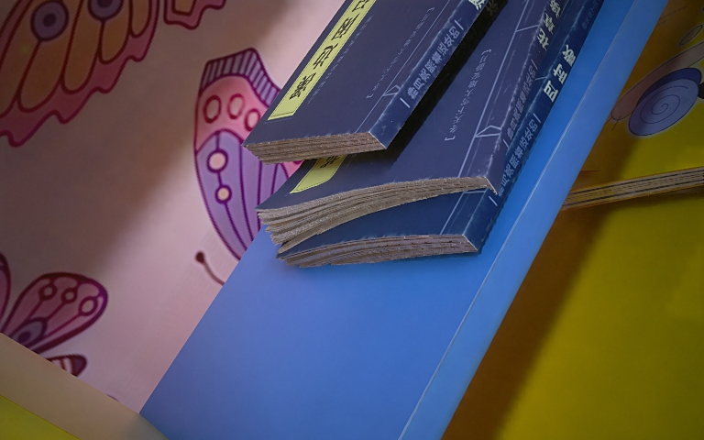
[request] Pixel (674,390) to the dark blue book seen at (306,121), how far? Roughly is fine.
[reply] About 7 inches
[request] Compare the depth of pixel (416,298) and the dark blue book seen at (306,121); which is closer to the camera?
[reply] Pixel (416,298)
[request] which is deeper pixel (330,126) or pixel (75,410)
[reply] Pixel (330,126)
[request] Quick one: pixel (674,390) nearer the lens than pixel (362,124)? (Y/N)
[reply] N
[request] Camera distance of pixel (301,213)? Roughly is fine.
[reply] About 12 inches
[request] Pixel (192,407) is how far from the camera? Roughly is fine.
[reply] About 13 inches
